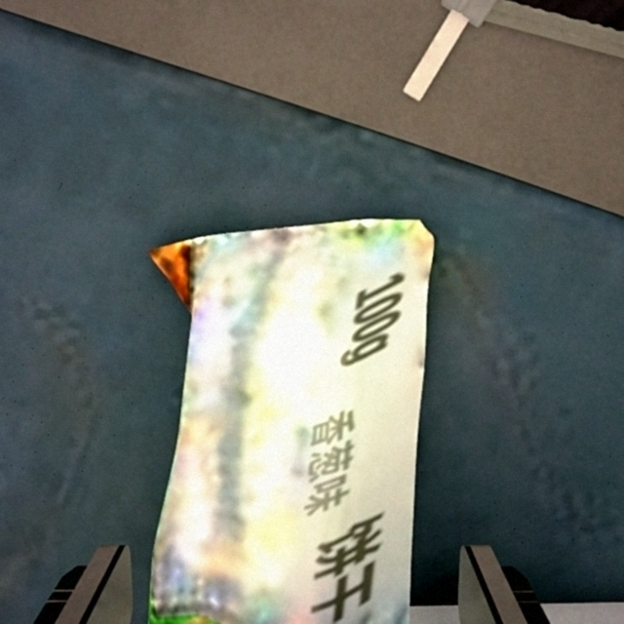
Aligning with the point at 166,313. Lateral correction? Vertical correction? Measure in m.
0.051 m to the left and 0.051 m up
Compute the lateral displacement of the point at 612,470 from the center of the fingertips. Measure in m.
0.121 m to the right
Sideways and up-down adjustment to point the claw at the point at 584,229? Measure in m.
0.108 m to the right and 0.082 m up
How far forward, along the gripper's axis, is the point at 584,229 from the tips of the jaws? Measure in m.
0.095 m
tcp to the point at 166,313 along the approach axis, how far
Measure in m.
0.089 m
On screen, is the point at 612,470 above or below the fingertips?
above
